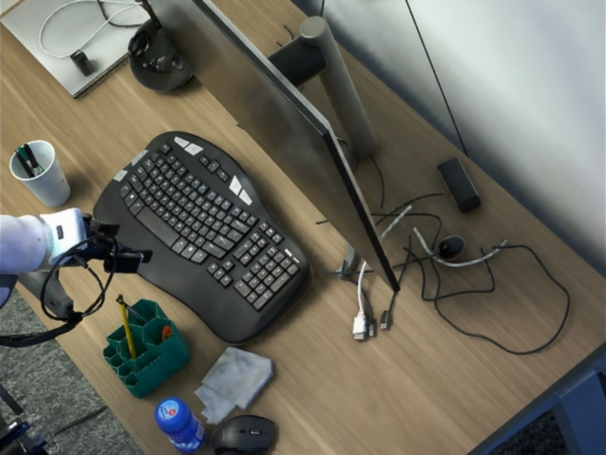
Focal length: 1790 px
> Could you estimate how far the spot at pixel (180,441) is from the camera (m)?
2.88
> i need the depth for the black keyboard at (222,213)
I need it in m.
3.11
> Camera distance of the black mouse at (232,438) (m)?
2.86
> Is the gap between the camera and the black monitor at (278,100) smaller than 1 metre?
No.
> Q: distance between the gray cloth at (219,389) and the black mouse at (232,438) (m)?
0.12
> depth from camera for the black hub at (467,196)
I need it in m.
3.00
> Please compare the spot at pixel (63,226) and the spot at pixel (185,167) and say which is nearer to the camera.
spot at pixel (63,226)
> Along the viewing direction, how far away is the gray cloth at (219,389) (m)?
2.96
